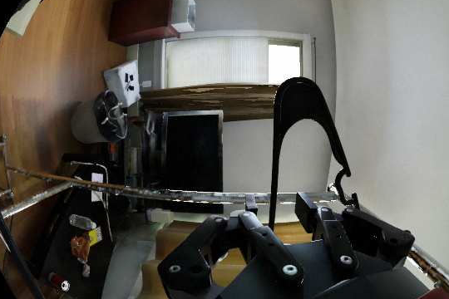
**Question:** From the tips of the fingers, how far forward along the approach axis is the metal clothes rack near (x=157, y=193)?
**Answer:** That'd be 23.4 cm.

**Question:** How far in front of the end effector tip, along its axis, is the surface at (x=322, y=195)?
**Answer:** 23.3 cm more.

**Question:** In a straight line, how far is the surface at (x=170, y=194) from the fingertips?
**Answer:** I estimate 31.5 cm.

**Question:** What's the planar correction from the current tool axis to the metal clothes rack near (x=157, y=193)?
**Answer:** To center the metal clothes rack near (x=157, y=193) on the tool axis, the gripper moves 22.5 cm to the left and 8.5 cm down.

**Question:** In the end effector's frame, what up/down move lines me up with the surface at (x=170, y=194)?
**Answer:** The TCP, moving up or down in gripper coordinates to center on the surface at (x=170, y=194), needs to go 8.6 cm down.

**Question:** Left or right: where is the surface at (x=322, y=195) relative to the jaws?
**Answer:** It's right for the surface at (x=322, y=195).

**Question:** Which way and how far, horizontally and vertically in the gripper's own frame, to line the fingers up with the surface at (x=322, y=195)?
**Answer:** In the end effector's frame, pointing the fingers straight at the surface at (x=322, y=195) calls for a shift of 16.9 cm to the right and 9.3 cm down.

